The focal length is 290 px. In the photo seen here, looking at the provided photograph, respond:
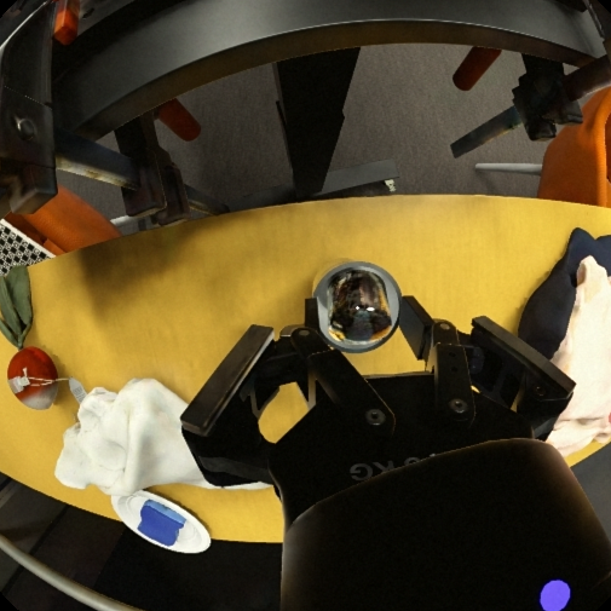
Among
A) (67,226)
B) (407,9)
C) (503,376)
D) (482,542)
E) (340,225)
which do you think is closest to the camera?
(482,542)

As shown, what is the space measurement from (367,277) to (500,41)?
0.148m

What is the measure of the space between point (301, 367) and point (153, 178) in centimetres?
11.7

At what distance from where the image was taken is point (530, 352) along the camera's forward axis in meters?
0.091

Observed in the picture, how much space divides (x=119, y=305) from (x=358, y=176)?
806 millimetres

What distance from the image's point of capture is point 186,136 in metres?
0.199

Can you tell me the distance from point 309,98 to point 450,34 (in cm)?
21.6

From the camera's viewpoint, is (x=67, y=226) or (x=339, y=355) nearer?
(x=339, y=355)

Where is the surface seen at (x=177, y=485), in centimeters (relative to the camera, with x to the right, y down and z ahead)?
(-17.5, 24.6, 31.6)

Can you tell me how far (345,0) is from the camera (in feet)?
0.202

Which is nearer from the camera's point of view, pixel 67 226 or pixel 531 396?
pixel 531 396

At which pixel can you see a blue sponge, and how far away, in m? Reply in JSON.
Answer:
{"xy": [156, 517], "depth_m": 0.301}

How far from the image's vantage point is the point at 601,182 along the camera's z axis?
0.302 meters

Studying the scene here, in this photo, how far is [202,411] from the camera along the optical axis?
0.076 m

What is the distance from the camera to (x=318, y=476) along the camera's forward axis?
2.49 inches

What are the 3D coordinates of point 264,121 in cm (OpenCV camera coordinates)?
(-14.7, -65.3, 88.1)

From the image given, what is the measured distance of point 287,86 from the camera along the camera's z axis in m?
0.214

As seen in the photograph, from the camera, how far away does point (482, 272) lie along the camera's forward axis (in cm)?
25.0
